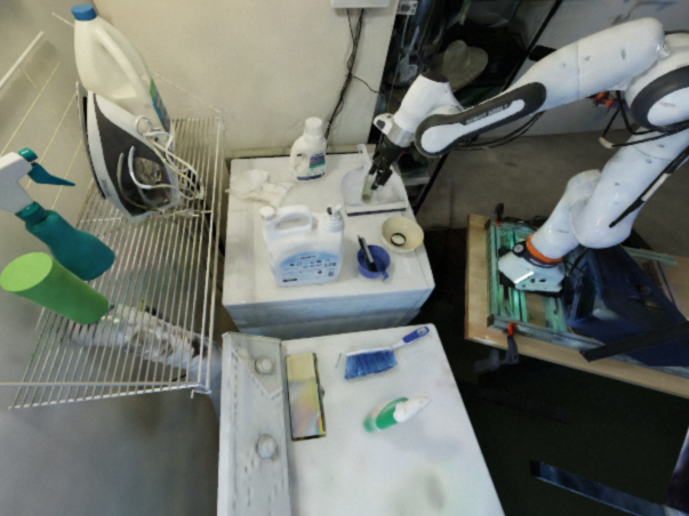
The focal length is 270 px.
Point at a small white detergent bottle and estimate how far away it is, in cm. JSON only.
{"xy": [305, 168], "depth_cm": 104.5}
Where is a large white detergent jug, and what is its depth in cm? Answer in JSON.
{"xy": [298, 242], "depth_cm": 72.4}
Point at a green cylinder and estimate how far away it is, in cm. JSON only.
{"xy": [25, 271], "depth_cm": 39.3}
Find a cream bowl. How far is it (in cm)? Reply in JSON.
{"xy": [409, 233], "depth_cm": 96.3}
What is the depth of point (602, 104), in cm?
103.7
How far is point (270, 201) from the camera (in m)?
1.034
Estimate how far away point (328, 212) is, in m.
0.699
